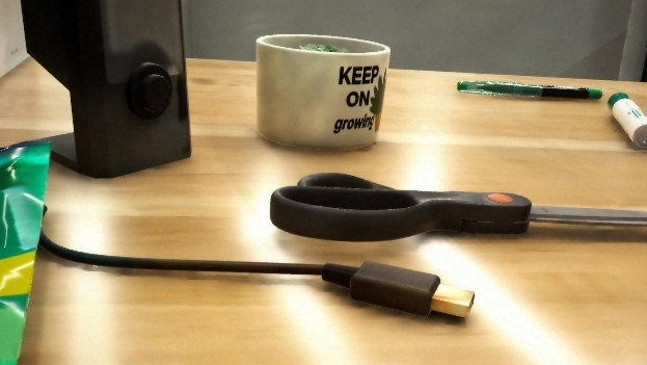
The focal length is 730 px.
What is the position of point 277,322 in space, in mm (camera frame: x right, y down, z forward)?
(-14, 44, 231)

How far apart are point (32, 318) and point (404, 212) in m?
0.138

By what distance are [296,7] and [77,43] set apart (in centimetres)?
159.2

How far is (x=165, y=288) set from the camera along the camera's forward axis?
0.248m

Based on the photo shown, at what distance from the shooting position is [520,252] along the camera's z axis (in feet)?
0.980

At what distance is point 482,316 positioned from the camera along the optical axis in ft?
0.798

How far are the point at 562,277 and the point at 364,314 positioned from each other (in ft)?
0.286

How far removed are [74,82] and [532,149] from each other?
277mm

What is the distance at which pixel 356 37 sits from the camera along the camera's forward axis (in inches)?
71.48

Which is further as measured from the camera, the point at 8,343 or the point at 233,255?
the point at 233,255

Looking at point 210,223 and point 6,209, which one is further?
point 210,223

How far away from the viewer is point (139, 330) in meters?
0.221

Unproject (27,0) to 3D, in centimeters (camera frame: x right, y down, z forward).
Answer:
(-14.3, -8.8, 35.6)

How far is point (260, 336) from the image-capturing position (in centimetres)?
22.2

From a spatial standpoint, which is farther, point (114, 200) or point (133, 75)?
point (133, 75)

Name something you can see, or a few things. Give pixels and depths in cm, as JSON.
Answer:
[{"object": "green marker", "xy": [537, 92], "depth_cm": 62.5}, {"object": "white plant pot", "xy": [323, 108], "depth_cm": 41.2}]

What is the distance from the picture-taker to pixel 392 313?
241 mm

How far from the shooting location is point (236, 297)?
0.245 meters
